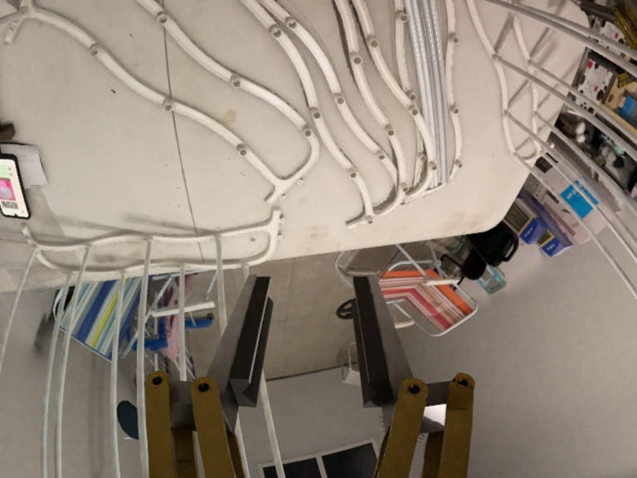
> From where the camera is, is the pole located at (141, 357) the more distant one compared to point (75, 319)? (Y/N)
N
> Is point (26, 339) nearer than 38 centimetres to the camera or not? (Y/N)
N
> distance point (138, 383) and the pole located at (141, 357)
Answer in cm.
4.6
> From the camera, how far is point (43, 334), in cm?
100.6
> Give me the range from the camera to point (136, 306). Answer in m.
1.095
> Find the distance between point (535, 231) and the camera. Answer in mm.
1469
